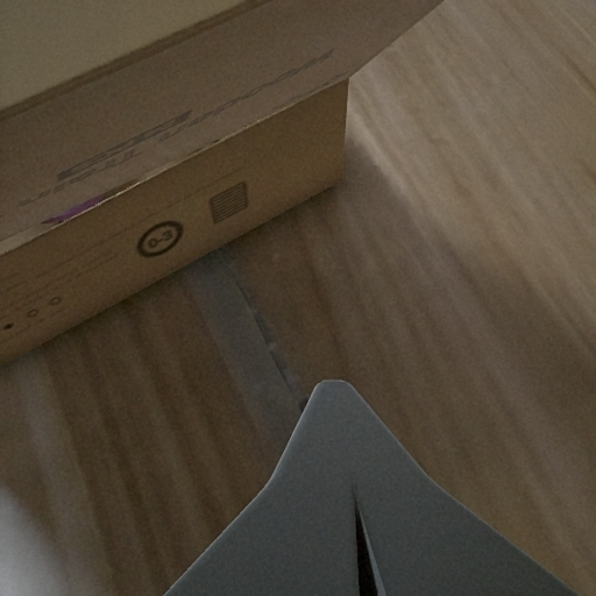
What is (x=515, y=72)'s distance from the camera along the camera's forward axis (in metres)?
0.35

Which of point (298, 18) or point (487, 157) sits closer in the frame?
point (298, 18)

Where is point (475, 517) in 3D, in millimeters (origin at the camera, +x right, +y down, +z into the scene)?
(14, 18, 57)

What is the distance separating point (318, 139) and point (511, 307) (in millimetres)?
102

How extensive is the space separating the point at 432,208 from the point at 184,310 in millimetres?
115

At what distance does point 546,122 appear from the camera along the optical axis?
0.33 m

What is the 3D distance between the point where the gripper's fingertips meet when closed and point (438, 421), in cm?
16.6

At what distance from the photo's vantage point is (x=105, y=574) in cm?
23.2

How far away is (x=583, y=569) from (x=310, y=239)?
0.524 ft

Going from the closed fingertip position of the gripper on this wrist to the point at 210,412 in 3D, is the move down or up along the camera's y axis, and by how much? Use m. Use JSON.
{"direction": "down", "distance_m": 0.026}

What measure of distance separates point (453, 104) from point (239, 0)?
0.853ft

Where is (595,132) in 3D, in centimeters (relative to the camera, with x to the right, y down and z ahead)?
(13.9, -7.7, 32.7)

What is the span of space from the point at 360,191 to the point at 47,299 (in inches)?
5.49

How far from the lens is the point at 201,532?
239 millimetres

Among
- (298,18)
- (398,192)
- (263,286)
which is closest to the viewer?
(298,18)

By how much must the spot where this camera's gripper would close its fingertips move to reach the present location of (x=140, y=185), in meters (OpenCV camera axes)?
(-0.058, -0.054, 0.133)

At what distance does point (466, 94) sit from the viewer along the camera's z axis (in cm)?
33.8

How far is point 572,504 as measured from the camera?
244 millimetres

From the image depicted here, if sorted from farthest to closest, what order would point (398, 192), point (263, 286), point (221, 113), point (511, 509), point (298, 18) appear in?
point (398, 192)
point (263, 286)
point (511, 509)
point (221, 113)
point (298, 18)

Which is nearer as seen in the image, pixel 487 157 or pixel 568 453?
pixel 568 453

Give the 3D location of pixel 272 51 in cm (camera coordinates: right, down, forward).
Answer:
(-0.5, -4.7, 13.3)

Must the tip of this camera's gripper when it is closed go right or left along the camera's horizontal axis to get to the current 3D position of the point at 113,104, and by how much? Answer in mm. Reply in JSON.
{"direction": "left", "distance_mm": 34}

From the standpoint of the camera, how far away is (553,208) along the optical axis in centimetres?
30.5

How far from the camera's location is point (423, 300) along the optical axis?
283 millimetres

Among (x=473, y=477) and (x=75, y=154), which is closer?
(x=75, y=154)

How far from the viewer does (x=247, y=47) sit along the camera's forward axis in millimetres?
118

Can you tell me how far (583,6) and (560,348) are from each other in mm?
205
